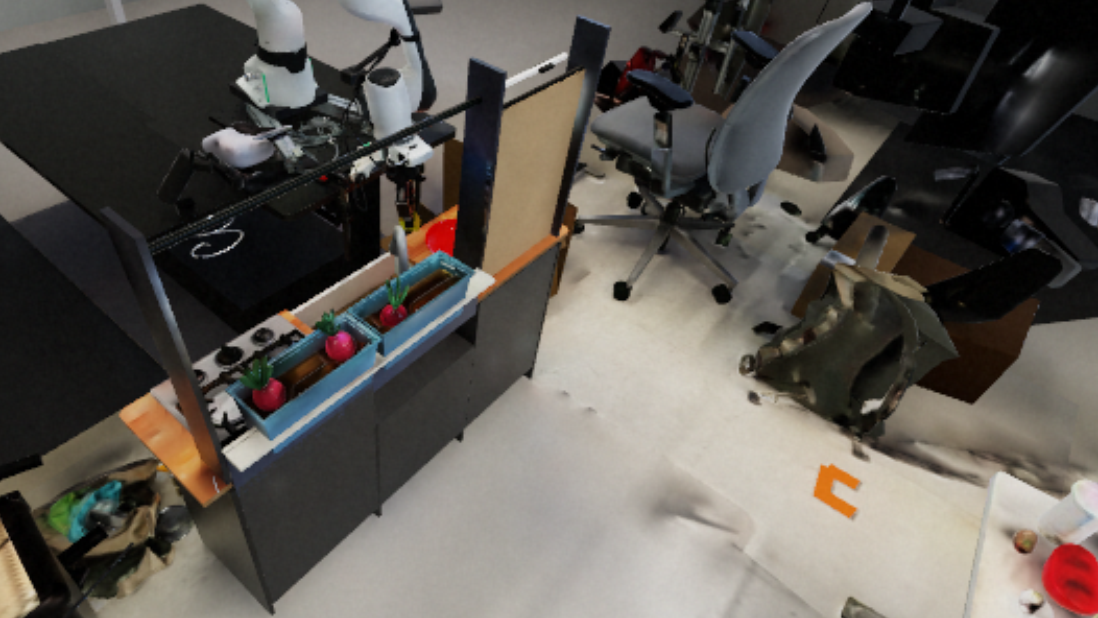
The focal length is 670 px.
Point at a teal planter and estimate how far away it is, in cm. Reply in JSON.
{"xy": [305, 391], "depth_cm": 111.4}
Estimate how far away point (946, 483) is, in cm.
201.4
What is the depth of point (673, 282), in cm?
258.2
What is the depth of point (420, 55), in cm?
142.2
